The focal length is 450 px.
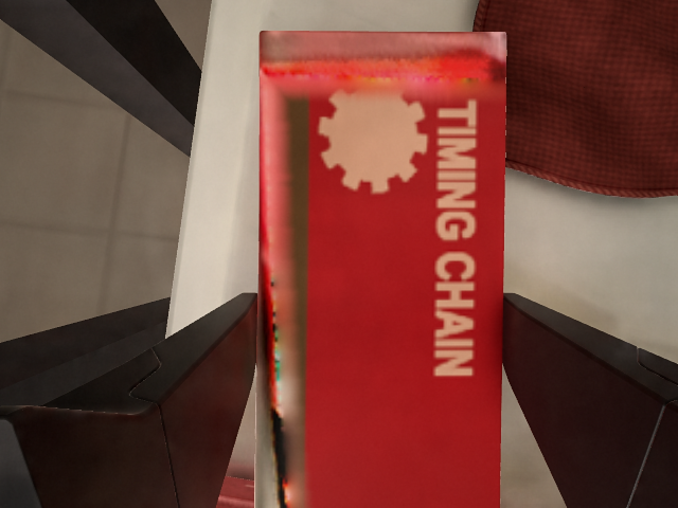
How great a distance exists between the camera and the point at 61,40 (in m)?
0.68

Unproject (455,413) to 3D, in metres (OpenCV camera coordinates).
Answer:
(0.027, 0.037, 0.105)

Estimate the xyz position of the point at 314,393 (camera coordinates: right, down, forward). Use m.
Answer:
(-0.006, 0.032, 0.104)

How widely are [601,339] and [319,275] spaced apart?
0.189 feet

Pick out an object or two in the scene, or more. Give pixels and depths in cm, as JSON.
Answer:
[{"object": "red chain box", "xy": [340, 249], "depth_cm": 10.4}]

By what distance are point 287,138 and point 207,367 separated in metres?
0.06

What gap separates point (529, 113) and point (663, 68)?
51 millimetres

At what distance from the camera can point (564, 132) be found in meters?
0.16

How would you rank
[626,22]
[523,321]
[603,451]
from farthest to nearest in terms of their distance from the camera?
1. [626,22]
2. [523,321]
3. [603,451]

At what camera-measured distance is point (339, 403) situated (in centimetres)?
10.4

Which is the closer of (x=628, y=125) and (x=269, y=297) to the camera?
(x=269, y=297)

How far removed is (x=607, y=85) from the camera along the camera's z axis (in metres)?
0.16

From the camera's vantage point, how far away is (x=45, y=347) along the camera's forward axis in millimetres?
727

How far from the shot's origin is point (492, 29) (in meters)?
0.16

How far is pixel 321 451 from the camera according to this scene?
0.10 m

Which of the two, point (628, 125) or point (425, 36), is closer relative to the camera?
point (425, 36)

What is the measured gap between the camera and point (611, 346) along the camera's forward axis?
0.254ft

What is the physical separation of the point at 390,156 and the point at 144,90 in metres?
0.91
